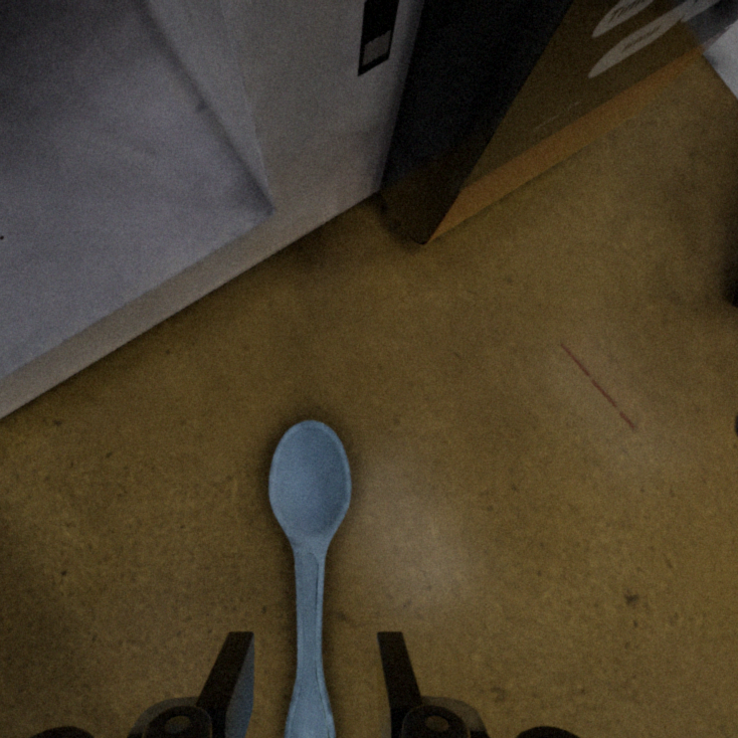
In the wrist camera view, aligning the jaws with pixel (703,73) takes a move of 18 cm right and 23 cm up.
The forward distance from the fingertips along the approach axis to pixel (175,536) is 7 cm.
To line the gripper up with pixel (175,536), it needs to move 6 cm left.
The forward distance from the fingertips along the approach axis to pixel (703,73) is 7 cm.
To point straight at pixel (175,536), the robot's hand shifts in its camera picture up.
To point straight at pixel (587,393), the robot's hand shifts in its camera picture up.
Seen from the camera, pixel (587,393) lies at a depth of 20 cm.
